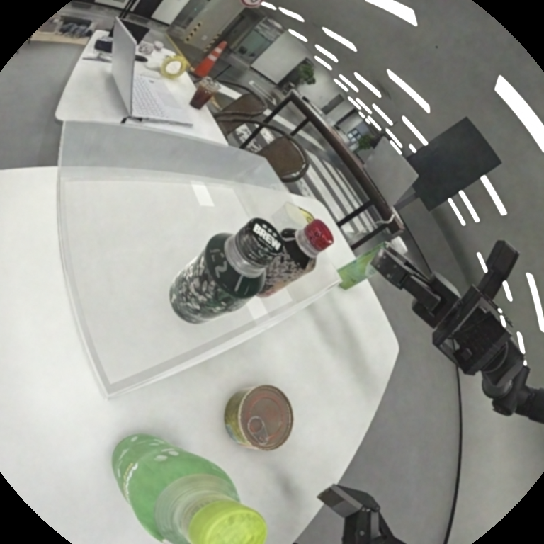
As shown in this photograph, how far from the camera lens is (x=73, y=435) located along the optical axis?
0.347 feet

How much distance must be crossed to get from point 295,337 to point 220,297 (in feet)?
0.655

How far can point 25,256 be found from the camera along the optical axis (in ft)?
0.443

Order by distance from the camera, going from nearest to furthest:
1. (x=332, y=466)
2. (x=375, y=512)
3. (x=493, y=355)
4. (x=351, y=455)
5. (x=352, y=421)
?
(x=375, y=512), (x=493, y=355), (x=332, y=466), (x=351, y=455), (x=352, y=421)

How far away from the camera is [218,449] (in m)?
0.188

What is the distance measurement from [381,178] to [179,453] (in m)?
1.313

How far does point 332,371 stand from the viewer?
1.226 feet

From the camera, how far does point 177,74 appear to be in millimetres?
723

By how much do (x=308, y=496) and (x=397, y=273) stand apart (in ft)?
1.061

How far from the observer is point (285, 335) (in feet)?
1.118

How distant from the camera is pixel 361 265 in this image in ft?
1.629

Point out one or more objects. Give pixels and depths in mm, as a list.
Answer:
- dark bottle (195, 291): 193 mm
- chair (290, 161): 1276 mm
- red round can (250, 423): 200 mm
- green bottle (174, 495): 60 mm
- laptop (131, 87): 367 mm

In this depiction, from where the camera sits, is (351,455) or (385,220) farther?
(385,220)

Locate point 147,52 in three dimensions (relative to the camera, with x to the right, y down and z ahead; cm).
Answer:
(-65.7, -116.2, 70.4)

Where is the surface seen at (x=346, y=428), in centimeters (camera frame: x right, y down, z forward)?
(12.9, 27.1, 32.4)

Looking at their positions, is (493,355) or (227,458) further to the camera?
(493,355)

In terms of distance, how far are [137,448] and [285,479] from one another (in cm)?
20.6

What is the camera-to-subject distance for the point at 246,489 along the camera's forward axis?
0.175 m
